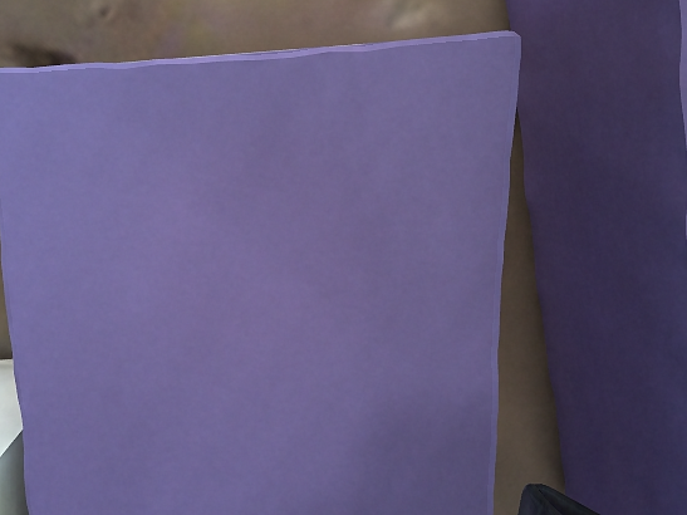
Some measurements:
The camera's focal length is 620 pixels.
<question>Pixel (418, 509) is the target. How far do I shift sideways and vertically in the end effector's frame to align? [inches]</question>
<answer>It's 1.7 inches to the right and 0.9 inches down.</answer>
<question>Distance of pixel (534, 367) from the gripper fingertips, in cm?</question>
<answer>It measures 12.5 centimeters.</answer>
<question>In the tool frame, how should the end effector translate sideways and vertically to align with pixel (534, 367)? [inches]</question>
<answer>The alignment correction needed for pixel (534, 367) in the end effector's frame is 3.7 inches to the right and 0.9 inches down.</answer>
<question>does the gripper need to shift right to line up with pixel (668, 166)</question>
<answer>Yes</answer>
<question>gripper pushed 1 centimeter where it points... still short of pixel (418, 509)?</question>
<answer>Yes</answer>
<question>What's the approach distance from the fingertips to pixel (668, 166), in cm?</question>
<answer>3.6 centimeters forward.</answer>
